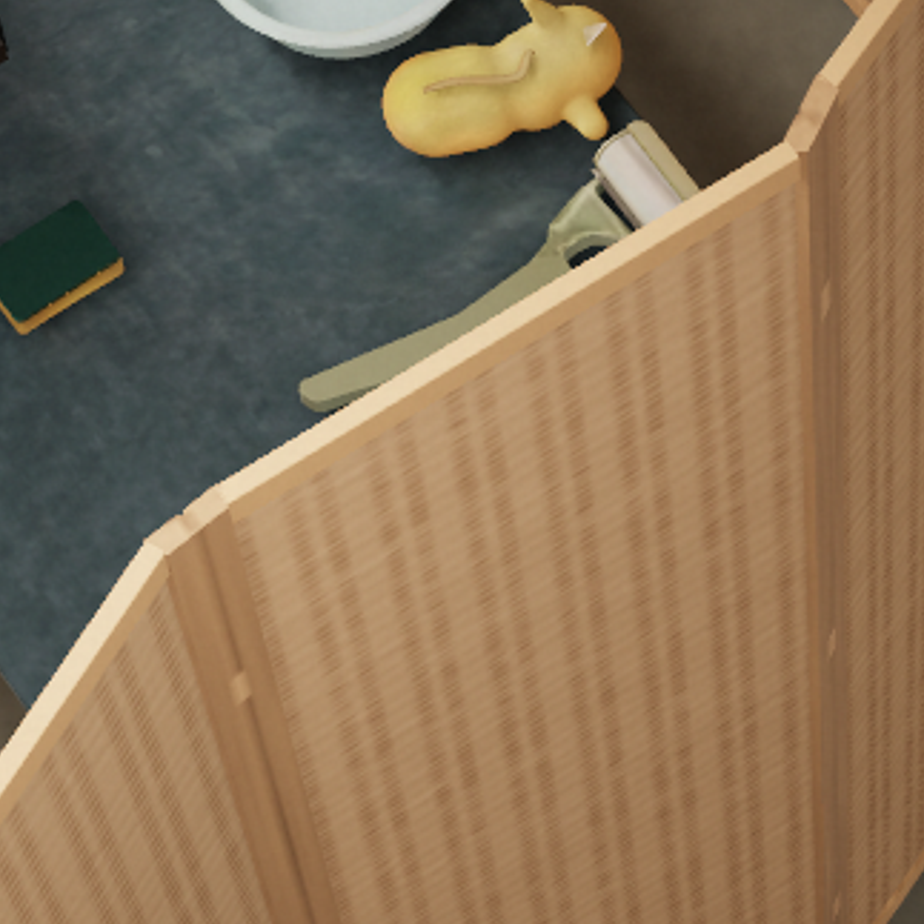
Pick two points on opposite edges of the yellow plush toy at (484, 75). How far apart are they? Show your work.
Real size ~ 20.9 cm
Opposite edges: (386, 86), (620, 60)
Size in pixels = sqrt((620 - 386)**2 + (86 - 60)**2) = 235 px
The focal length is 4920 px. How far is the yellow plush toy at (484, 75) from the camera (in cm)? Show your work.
Depth = focal length * real size / size in pixels = 4920 * 20.9 / 235 = 437.6 cm
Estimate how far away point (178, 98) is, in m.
4.487
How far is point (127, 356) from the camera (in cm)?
437.6
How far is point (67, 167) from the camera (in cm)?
446.8
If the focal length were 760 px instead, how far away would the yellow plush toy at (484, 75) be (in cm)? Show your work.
Depth = focal length * real size / size in pixels = 760 * 20.9 / 235 = 67.6 cm
